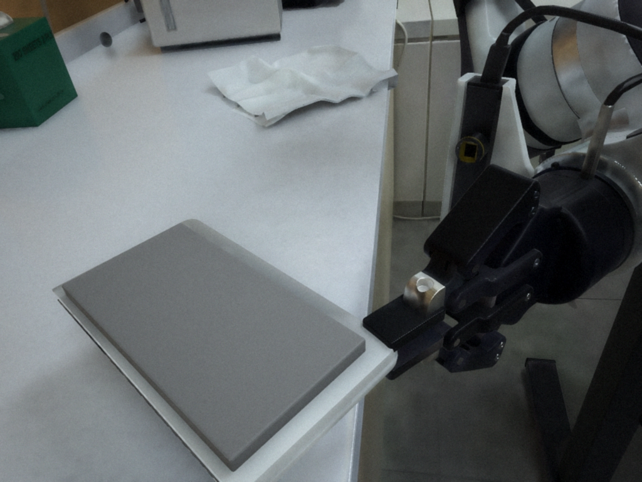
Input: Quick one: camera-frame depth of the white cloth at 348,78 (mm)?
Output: 693
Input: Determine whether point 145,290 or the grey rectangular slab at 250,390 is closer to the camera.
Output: grey rectangular slab at 250,390
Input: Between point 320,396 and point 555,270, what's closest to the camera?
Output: point 320,396
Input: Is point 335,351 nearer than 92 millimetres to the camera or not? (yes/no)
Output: no
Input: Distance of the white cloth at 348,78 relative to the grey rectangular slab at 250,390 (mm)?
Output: 577
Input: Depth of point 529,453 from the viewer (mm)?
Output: 1114
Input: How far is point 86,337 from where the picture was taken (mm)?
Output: 337
